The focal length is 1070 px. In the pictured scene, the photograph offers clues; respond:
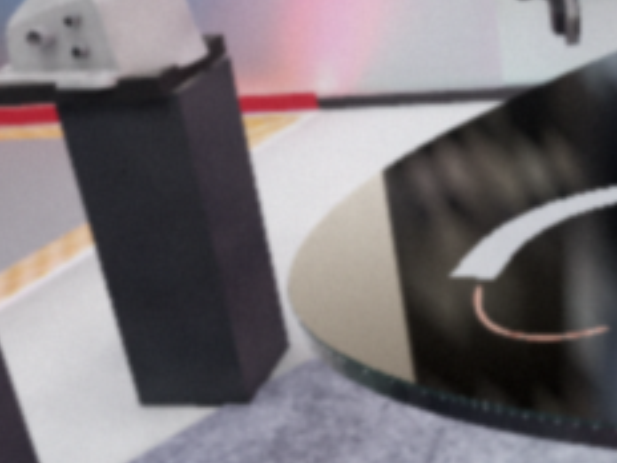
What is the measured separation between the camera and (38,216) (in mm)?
1993

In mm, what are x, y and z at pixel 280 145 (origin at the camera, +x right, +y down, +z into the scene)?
(-50, -171, 2159)

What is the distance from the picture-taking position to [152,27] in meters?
1.125

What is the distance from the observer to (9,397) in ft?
2.781

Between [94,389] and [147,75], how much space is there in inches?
17.73

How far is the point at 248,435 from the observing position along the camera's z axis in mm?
1198

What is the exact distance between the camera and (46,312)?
160.8 cm

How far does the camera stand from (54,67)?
116.2 cm

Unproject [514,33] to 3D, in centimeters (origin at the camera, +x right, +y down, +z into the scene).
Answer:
(41.6, -40.0, 213.3)

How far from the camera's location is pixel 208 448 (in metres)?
1.188

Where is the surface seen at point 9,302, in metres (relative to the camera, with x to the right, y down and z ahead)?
(-0.435, 0.106, 1.664)

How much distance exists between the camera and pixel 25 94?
1.155 meters

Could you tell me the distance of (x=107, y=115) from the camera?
1153 mm
